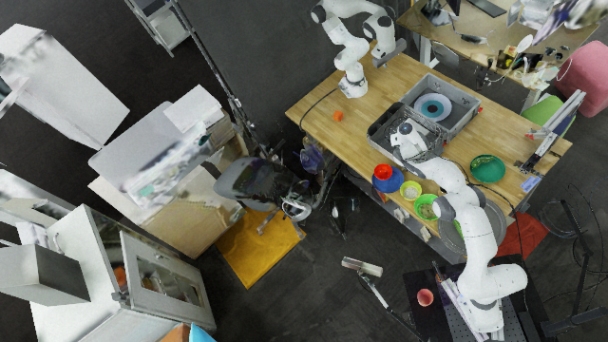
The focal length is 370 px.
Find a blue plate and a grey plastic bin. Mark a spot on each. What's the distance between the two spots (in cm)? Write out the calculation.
Blue plate: pixel (396, 180), depth ≈ 219.0 cm
Grey plastic bin: pixel (461, 102), depth ≈ 230.7 cm
Gap across the image ≈ 66.0 cm
Depth gap = 230.7 - 219.0 = 11.7 cm
Distance = √(gap across the image² + depth gap²) = √(66.0² + 11.7²) = 67.0 cm
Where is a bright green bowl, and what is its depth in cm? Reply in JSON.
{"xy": [429, 199], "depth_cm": 205.5}
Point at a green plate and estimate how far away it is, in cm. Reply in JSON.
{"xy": [497, 171], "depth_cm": 206.9}
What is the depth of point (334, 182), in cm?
309.9
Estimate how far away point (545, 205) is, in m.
2.644
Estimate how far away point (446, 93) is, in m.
2.362
